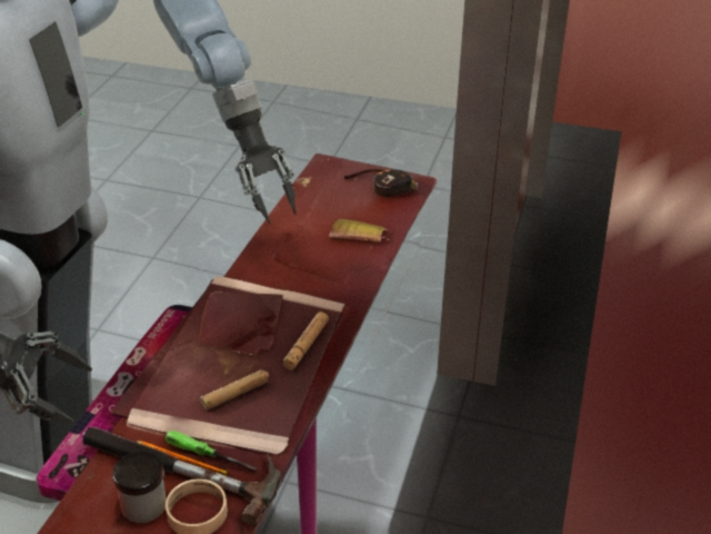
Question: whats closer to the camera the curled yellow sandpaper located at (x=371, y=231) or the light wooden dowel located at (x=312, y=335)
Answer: light wooden dowel

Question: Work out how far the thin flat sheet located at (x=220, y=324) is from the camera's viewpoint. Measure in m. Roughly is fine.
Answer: 1.9

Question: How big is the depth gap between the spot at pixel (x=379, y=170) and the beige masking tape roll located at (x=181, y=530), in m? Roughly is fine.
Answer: 0.8

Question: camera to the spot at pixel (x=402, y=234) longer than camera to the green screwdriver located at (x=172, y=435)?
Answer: Yes.

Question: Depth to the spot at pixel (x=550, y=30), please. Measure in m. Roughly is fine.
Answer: 3.1

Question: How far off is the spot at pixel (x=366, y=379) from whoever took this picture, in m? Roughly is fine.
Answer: 2.8

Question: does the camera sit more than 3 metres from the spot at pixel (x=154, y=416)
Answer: No.

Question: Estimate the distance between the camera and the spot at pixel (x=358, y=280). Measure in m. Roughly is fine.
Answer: 2.0

